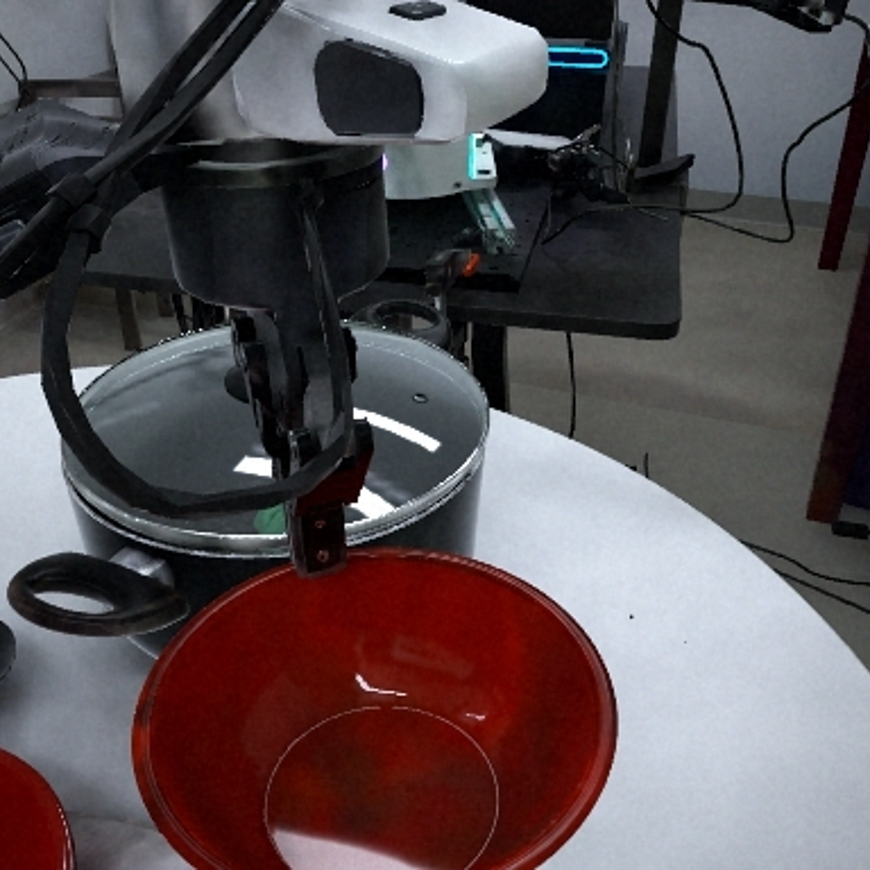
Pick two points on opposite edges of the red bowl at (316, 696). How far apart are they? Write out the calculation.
Real size ≈ 16.1 cm
Edges: (136, 709), (616, 709)
Apparent size = 616 - 136 = 480 px
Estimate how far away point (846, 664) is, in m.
0.540
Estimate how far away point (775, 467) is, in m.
2.052
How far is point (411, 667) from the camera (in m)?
0.394
